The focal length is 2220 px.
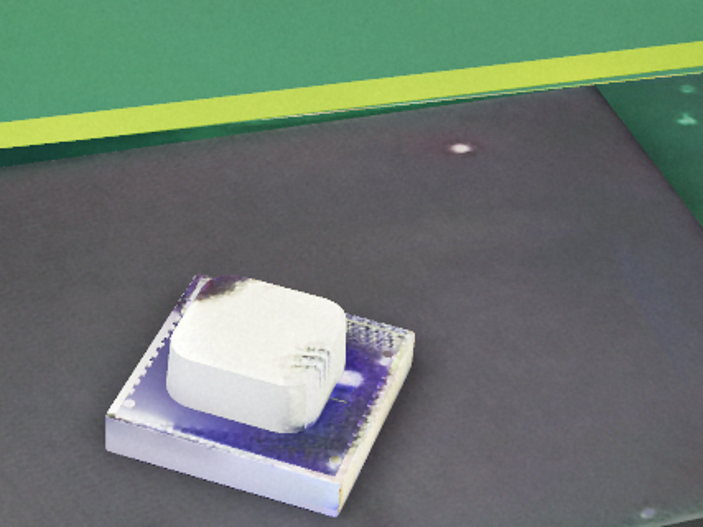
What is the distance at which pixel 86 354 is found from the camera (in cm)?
82.1

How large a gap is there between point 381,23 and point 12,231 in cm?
154.1

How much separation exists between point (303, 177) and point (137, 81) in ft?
4.515

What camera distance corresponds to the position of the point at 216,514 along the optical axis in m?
0.761

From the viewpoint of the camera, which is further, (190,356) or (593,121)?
(593,121)

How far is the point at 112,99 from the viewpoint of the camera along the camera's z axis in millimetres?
2242

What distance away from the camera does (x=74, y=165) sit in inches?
35.90

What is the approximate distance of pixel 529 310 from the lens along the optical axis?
859 millimetres

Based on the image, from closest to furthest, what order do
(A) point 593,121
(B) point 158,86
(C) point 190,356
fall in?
(C) point 190,356 < (A) point 593,121 < (B) point 158,86

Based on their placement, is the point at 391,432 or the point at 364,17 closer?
the point at 391,432

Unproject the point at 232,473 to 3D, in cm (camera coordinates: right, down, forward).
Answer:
(-4.1, 7.3, 76.7)

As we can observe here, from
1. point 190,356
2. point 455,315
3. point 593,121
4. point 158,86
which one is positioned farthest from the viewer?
point 158,86

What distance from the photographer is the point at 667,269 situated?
0.885 m

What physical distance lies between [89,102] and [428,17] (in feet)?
1.315

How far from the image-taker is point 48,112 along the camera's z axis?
7.270ft

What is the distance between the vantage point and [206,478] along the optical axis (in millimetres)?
773

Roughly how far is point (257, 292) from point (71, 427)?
8.2cm

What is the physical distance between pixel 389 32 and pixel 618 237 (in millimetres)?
1497

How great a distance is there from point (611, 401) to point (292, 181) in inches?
6.83

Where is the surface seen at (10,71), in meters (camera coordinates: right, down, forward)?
(-0.349, -0.196, 2.268)

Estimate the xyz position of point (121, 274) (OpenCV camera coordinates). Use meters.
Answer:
(-0.089, 0.004, 0.859)

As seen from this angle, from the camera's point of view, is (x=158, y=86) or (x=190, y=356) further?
(x=158, y=86)

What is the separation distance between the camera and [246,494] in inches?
30.31
